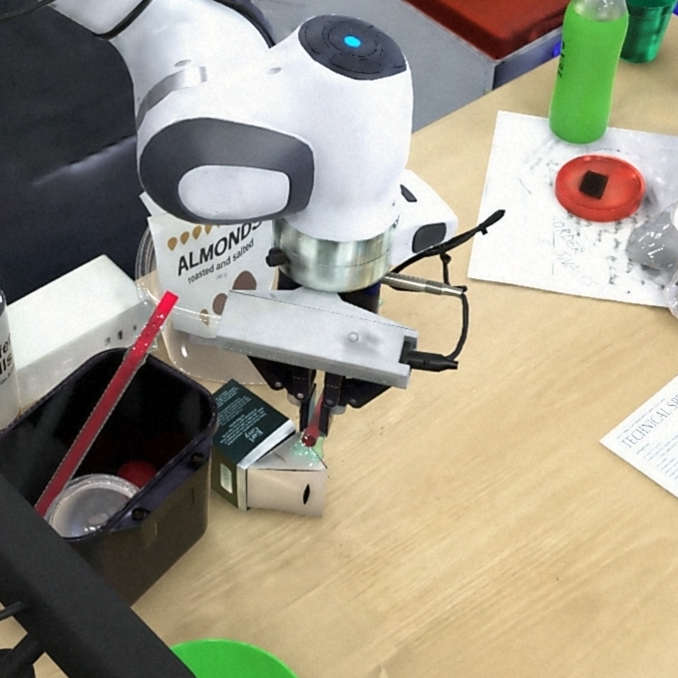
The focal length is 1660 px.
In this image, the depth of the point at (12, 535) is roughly 77 cm.
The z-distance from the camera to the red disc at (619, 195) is 177 cm.
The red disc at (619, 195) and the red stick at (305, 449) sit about 65 cm from each other.
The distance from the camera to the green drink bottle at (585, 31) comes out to 173 cm.
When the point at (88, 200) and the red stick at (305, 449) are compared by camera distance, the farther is the point at (88, 200).
